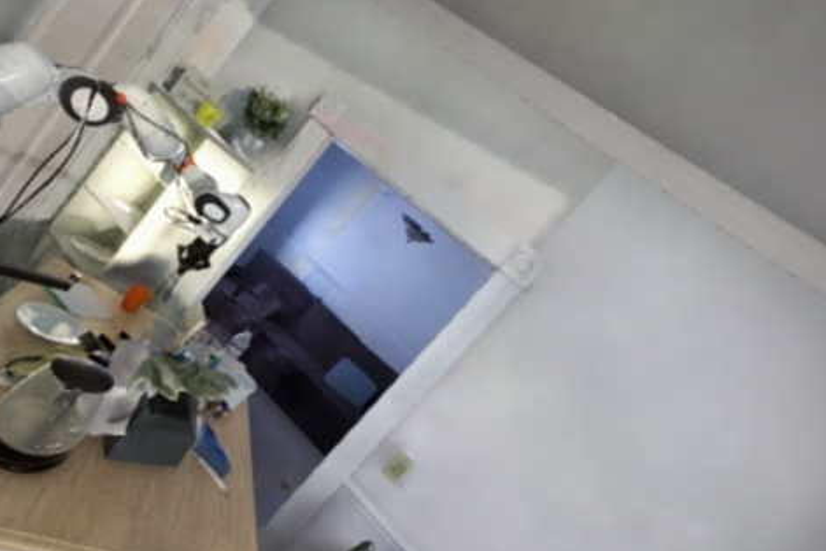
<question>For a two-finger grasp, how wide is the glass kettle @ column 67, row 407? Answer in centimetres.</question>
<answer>14.9 cm</answer>
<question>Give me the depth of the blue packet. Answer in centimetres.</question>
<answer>110.7 cm</answer>
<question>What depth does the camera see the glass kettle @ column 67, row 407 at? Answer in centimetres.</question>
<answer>72.4 cm</answer>
